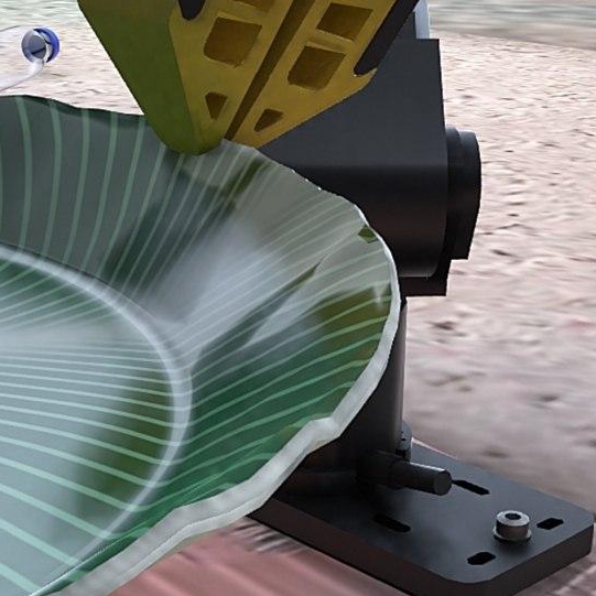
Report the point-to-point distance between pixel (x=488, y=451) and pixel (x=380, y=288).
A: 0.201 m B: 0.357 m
B
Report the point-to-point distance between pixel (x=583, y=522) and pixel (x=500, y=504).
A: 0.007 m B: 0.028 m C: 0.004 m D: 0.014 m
B
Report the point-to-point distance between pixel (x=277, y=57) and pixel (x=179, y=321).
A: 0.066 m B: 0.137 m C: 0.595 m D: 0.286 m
A
